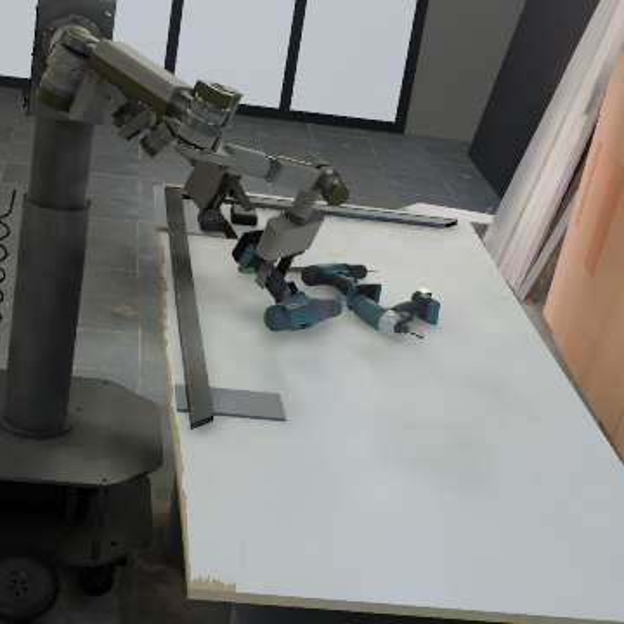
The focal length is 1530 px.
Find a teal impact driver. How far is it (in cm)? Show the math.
Pixel: (380, 319)
Edge pixels: (353, 302), (438, 316)
Span in pixels = sqrt((438 - 353)^2 + (316 - 302)^2) = 86 px
True span ≈ 20.1 cm
Distance = focal length * true span / span in pixels = 1530 * 20.1 / 86 = 357.6 cm
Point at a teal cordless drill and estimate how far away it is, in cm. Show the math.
Pixel: (337, 278)
Edge pixels: (301, 279), (381, 285)
Span in pixels = sqrt((381 - 301)^2 + (285 - 279)^2) = 80 px
True span ≈ 19.4 cm
Distance = focal length * true span / span in pixels = 1530 * 19.4 / 80 = 371.0 cm
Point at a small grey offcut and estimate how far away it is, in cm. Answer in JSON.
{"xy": [240, 403], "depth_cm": 289.6}
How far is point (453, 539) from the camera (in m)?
2.535
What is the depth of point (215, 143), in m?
2.888
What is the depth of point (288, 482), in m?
2.640
